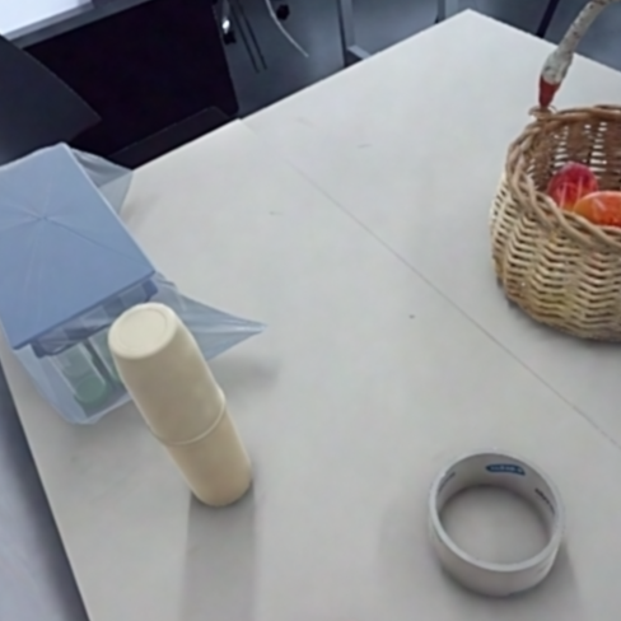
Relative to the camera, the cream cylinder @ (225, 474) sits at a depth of 478 mm.
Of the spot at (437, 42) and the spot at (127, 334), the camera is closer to the spot at (127, 334).
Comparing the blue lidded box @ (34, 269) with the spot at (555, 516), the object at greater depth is the blue lidded box @ (34, 269).
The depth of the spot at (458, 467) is 462 mm.
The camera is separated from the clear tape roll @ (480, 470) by 475 mm.
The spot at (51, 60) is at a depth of 1890 mm.
